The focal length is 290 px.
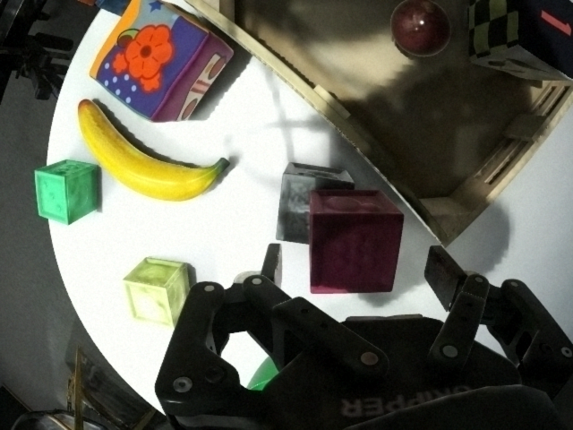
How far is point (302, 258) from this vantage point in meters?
0.290

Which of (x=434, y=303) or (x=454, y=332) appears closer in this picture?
(x=454, y=332)

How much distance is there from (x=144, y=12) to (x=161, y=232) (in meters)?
0.218

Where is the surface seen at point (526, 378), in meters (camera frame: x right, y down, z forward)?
(0.081, 0.055, 0.062)

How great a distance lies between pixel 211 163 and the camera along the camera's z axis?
0.869ft

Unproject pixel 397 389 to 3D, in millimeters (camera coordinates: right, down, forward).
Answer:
(30, 47, 65)

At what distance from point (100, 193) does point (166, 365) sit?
28.8 centimetres

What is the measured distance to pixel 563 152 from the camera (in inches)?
8.78

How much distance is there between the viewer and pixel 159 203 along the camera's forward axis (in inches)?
11.13

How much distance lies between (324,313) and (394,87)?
8.38 inches

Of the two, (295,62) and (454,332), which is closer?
(454,332)

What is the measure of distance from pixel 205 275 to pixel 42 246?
1635 millimetres

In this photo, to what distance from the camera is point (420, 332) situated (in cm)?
8.5

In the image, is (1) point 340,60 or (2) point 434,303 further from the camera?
(2) point 434,303

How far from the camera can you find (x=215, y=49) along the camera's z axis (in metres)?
0.182

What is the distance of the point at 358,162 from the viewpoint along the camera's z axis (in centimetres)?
25.4

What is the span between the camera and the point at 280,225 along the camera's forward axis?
221mm
